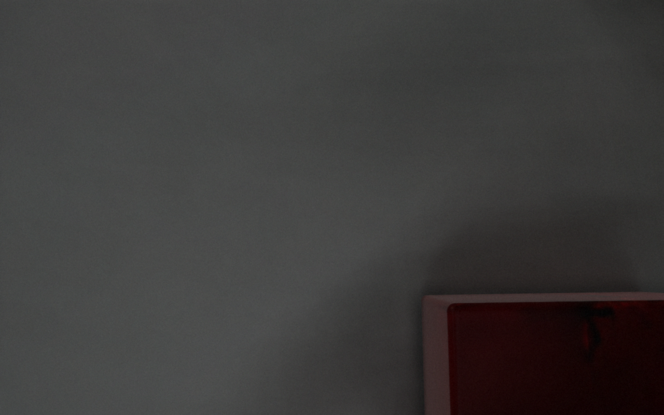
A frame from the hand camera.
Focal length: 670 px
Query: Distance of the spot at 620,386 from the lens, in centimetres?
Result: 10.2
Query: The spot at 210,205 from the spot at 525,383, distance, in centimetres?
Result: 8.4
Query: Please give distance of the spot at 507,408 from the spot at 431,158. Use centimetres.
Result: 6.8
